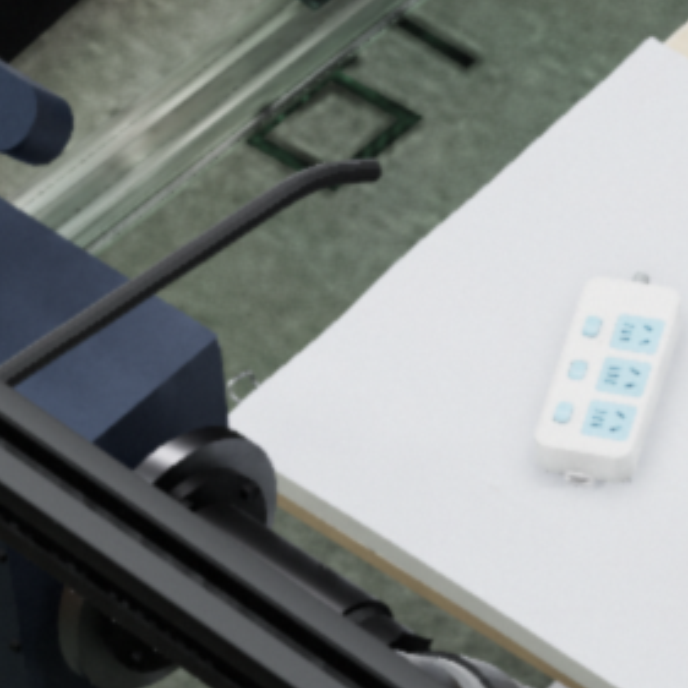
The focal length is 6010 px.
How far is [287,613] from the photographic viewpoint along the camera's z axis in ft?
7.583

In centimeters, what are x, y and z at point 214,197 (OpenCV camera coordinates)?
(-11.4, -12.9, 528.8)

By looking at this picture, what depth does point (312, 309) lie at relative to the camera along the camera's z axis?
5.189 metres

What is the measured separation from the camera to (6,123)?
10.917 feet

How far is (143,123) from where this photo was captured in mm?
5326

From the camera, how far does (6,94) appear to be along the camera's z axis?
3.331 meters

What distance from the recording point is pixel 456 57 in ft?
17.677

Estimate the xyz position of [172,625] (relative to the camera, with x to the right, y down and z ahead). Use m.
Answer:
(-0.067, 0.110, 2.347)

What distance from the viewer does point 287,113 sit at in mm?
5352

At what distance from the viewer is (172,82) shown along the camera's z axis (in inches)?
211.05

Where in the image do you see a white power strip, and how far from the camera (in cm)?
[623,339], 423.7 cm
